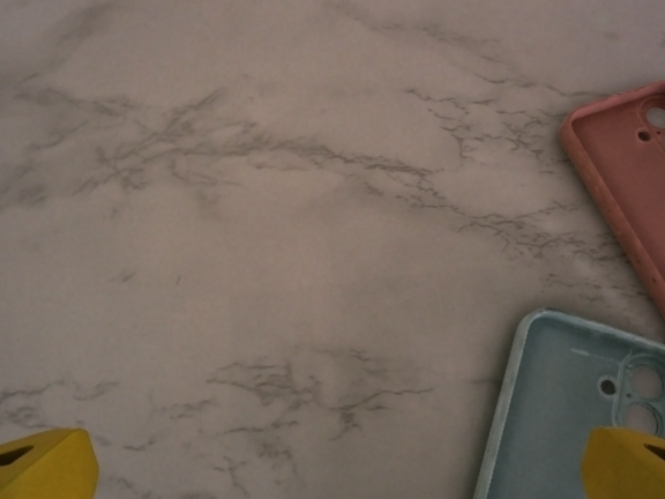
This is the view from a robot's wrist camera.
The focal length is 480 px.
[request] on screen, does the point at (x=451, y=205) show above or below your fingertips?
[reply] above
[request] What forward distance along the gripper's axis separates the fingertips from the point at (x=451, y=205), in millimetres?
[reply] 163
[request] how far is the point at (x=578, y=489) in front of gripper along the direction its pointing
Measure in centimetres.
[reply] 6
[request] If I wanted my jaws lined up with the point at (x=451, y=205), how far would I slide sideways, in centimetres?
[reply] 6 to the right
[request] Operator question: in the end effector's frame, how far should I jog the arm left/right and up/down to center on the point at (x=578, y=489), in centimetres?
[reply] 10 to the right; 10 down
